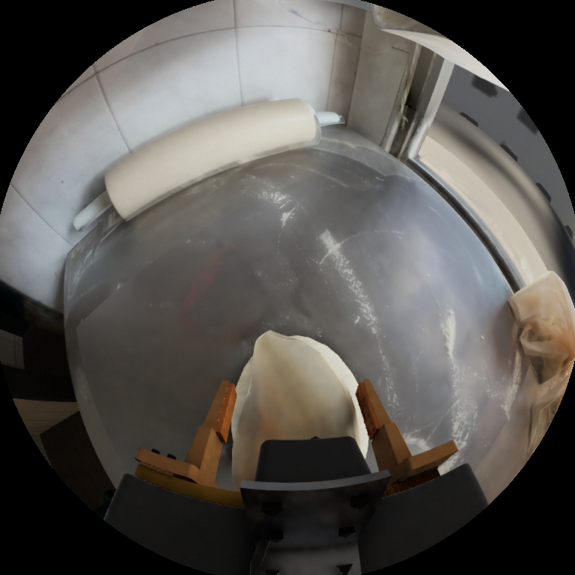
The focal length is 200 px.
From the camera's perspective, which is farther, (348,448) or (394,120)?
(394,120)

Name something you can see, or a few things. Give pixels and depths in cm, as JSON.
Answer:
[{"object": "white rolling pin", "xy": [153, 161], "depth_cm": 18.3}]

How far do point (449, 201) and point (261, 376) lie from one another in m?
0.472

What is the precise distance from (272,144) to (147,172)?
0.173 m

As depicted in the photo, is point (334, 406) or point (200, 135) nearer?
point (334, 406)

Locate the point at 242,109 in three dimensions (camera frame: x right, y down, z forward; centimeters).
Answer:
(-6.2, -24.7, 20.4)

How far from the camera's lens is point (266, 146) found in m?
0.240

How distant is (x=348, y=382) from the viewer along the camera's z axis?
0.139 meters

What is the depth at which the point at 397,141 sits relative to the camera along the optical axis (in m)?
0.314

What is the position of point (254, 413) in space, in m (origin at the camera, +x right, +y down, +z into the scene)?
(-0.021, 0.078, 0.109)

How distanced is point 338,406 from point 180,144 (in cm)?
30.8

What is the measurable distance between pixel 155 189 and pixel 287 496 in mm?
298

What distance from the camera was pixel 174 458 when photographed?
0.169ft

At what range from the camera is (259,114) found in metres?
0.208

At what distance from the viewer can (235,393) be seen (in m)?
0.109

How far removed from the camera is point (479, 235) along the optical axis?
28.2cm

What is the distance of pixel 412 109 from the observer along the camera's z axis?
23.1cm

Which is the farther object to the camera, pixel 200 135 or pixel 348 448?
pixel 200 135
